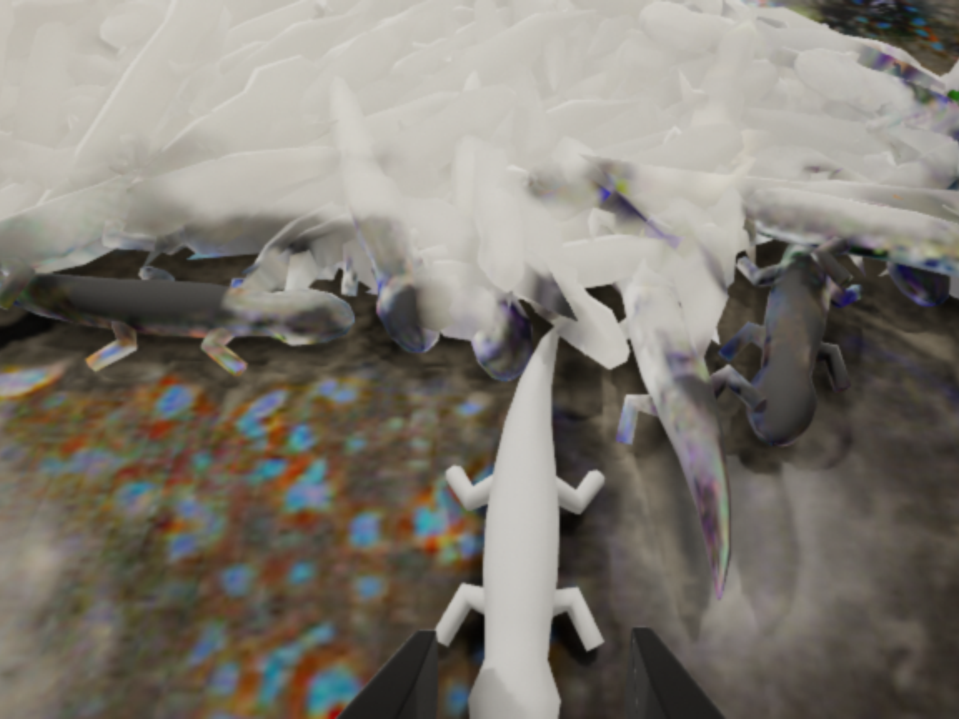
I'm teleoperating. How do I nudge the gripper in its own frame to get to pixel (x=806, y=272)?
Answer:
6.1 centimeters to the right, 4.0 centimeters up, 7.8 centimeters forward
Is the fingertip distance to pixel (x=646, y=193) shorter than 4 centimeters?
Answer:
no
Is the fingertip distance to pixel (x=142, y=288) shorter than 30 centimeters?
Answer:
yes
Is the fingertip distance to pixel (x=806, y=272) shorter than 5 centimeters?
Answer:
no
